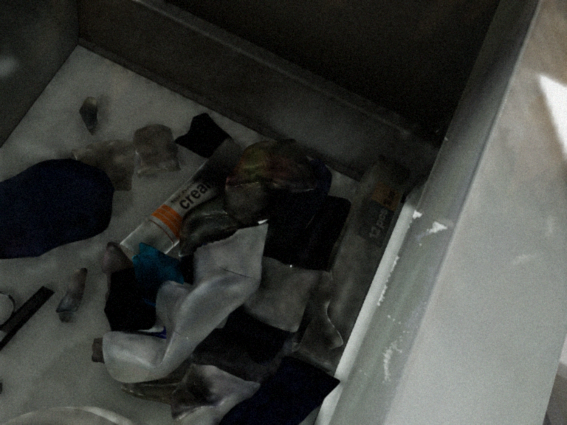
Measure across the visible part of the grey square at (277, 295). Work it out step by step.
True span ≈ 4.1 cm
Endpoints: (265, 323), (290, 267)
Span in the image = √((290 − 265)² + (323 − 267)²) = 61 px
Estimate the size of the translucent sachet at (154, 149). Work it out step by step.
True span ≈ 3.5 cm
Endpoints: (135, 152), (177, 146)
Span in the image = √((177 − 135)² + (152 − 146)²) = 42 px
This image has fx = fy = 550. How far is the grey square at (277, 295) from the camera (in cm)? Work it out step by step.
Distance = focal length × true span / span in the image = 550 × 4.1 / 61 = 37.0 cm
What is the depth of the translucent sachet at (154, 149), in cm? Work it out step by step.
Distance = focal length × true span / span in the image = 550 × 3.5 / 42 = 45.8 cm
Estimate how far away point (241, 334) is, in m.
0.37
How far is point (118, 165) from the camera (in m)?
0.46
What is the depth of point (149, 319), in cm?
40.1
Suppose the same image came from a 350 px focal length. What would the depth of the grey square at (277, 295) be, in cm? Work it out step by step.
Distance = focal length × true span / span in the image = 350 × 4.1 / 61 = 23.5 cm
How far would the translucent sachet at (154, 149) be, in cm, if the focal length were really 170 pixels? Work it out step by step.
Distance = focal length × true span / span in the image = 170 × 3.5 / 42 = 14.2 cm
